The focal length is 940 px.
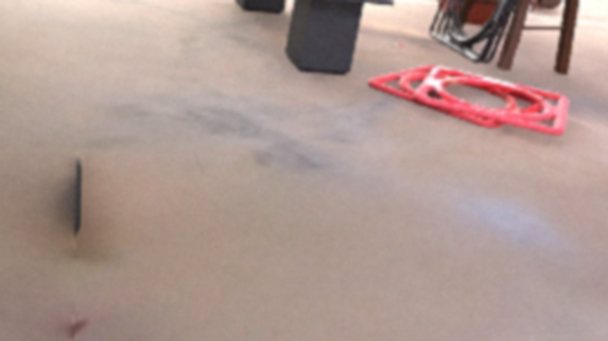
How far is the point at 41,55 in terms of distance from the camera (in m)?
2.033

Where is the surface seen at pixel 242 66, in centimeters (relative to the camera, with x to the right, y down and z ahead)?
(-14.6, -24.7, 222.5)

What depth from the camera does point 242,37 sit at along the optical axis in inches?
98.07

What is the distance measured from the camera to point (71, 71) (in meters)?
1.965

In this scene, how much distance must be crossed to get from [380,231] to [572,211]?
1.386ft

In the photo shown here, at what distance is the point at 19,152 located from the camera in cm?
151.7

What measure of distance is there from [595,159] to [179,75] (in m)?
0.896

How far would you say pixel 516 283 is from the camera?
141.2 centimetres

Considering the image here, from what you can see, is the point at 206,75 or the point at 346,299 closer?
the point at 346,299

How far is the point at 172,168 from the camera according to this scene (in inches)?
61.96

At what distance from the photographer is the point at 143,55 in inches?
85.43

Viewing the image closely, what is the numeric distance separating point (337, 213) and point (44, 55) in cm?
87.2

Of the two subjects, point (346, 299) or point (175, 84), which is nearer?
point (346, 299)

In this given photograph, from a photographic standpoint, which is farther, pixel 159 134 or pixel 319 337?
pixel 159 134

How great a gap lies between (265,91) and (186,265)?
2.813 feet

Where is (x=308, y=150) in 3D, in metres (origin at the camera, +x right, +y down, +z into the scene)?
(0.007, -0.039, 1.772)

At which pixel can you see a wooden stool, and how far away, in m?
(516,25), 2.604 m

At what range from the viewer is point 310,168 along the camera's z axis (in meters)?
1.688
